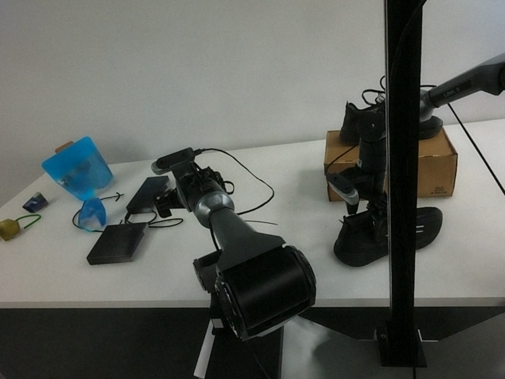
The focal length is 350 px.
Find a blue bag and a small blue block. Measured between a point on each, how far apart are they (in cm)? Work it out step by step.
Blue bag: at (70, 166), depth ≈ 126.3 cm
Small blue block: at (94, 212), depth ≈ 112.0 cm
Gap in the image plane ≈ 21.4 cm
Depth gap = 126.3 - 112.0 = 14.3 cm
Straight-line distance = sqrt(gap in the image plane^2 + depth gap^2) = sqrt(21.4^2 + 14.3^2) = 25.7 cm
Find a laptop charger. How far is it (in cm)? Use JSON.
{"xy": [161, 183], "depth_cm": 125.2}
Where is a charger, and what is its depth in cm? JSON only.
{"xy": [112, 248], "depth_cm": 97.4}
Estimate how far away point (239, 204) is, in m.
1.090
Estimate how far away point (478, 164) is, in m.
1.018
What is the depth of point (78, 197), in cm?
131.8
